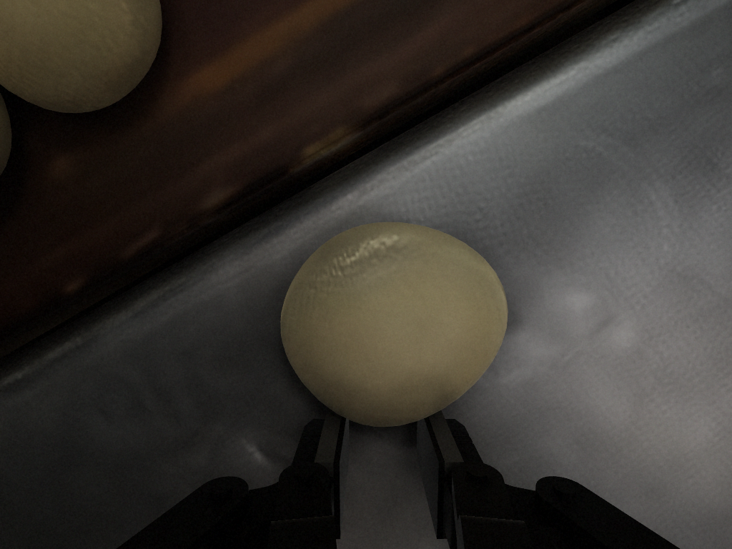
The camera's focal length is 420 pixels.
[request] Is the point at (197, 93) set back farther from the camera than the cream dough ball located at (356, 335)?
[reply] Yes.
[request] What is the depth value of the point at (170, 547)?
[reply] About 7.9 cm.
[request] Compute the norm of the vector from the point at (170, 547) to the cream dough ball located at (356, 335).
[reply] About 5.6 cm.
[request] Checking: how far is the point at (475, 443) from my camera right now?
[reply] About 15.1 cm.
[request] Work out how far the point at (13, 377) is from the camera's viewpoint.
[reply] About 14.9 cm.
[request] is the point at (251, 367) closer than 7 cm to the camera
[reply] No.
